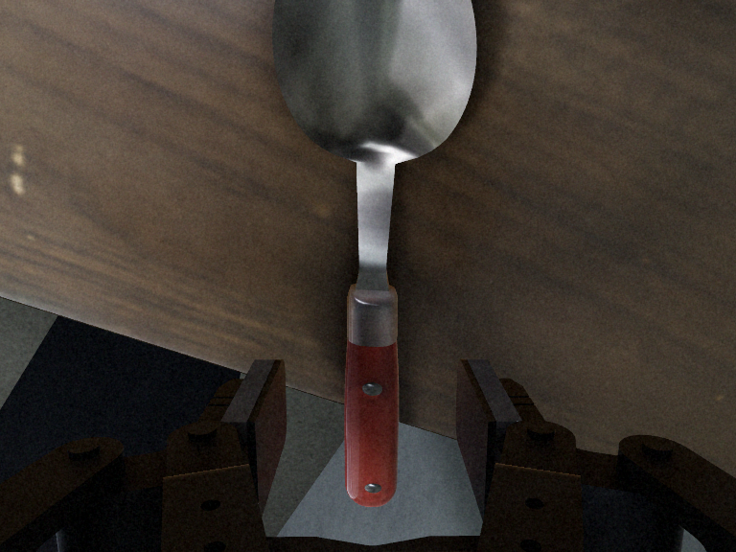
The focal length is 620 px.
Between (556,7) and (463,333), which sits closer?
(556,7)

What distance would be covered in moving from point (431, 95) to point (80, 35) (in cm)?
7.3

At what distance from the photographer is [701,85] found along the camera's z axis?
5.29 inches

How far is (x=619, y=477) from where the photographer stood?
0.105 metres

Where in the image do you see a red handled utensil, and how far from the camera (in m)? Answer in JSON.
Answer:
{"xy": [390, 109], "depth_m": 0.135}

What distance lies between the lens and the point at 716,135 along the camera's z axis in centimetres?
14.1

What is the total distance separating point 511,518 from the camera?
0.255 feet

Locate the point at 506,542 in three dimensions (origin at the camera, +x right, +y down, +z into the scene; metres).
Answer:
(0.016, 0.032, 0.073)

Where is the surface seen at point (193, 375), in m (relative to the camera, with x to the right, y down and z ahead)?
(-0.132, 0.075, 0.471)

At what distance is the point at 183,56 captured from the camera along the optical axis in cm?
13.1

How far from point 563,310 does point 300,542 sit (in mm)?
112

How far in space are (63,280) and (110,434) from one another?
275 millimetres

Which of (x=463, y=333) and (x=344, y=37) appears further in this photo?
(x=463, y=333)

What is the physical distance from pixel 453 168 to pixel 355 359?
58mm

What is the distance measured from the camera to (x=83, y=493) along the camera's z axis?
9.6cm

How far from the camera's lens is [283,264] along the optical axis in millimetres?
163

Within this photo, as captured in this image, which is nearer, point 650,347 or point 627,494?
point 627,494

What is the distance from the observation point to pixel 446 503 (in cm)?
98.3
